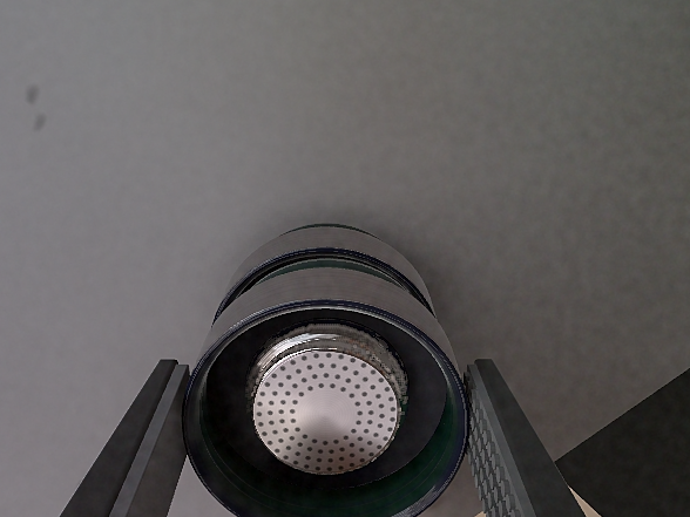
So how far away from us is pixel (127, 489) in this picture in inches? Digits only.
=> 4.8
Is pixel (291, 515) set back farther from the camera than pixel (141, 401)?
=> yes
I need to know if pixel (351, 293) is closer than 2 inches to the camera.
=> no
